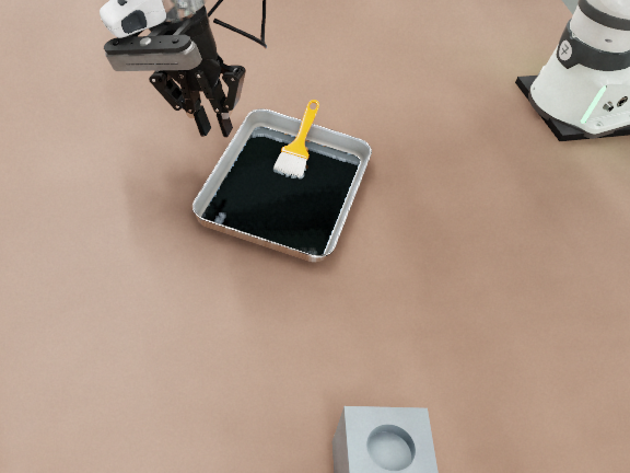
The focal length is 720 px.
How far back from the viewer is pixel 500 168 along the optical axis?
1171 millimetres

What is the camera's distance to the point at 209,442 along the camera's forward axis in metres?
0.783

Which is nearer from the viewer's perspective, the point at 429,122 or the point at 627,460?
the point at 627,460

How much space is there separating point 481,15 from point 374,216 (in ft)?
2.220

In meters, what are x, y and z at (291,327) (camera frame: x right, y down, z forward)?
(-0.030, 0.115, 0.899)

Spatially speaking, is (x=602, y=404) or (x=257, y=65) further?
(x=257, y=65)

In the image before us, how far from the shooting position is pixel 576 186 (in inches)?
45.95

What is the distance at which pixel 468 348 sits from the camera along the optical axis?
3.008 feet

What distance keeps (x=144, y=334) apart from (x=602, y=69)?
2.777 feet

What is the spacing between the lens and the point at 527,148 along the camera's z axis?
1.217m

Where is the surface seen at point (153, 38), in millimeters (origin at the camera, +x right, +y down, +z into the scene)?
(-192, -234, 854)

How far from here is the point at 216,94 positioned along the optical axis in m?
0.968

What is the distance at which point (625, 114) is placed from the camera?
1277 millimetres

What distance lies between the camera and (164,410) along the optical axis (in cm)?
80.2

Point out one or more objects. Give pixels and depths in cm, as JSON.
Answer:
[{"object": "metal tray", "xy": [276, 211], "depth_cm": 102.8}, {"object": "brush", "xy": [295, 158], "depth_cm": 109.6}]

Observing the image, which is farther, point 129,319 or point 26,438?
point 129,319

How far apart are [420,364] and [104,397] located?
377 mm

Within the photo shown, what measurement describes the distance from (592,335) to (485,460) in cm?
26.2
